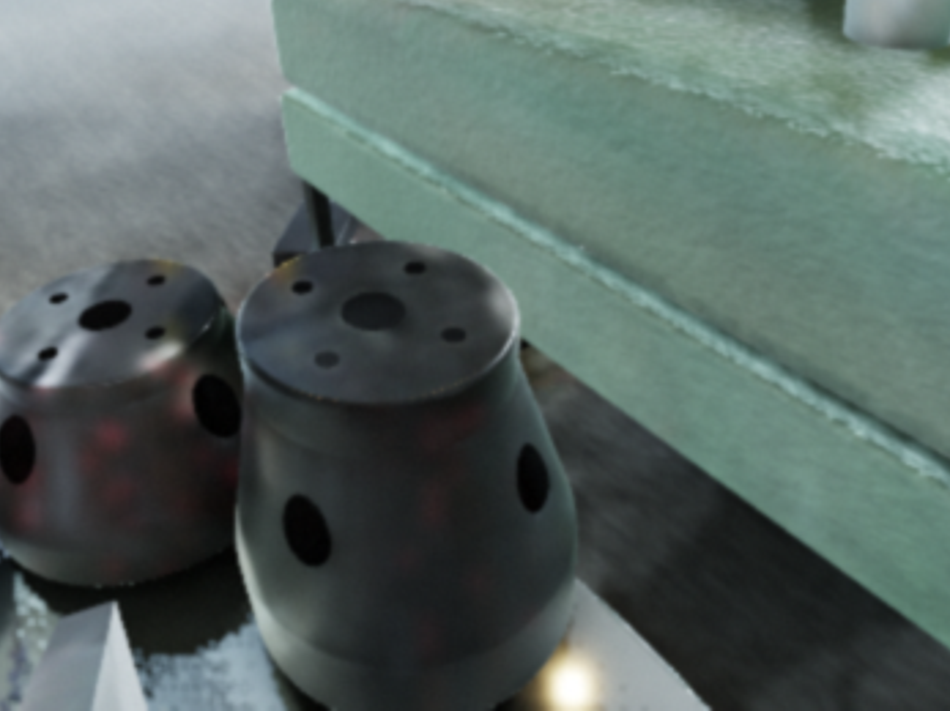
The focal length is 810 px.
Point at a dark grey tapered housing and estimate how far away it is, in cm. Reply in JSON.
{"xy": [135, 408], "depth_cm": 18.6}
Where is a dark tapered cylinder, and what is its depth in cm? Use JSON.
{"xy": [403, 370], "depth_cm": 14.0}
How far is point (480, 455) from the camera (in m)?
0.145
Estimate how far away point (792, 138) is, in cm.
24.7
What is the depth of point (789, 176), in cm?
24.6
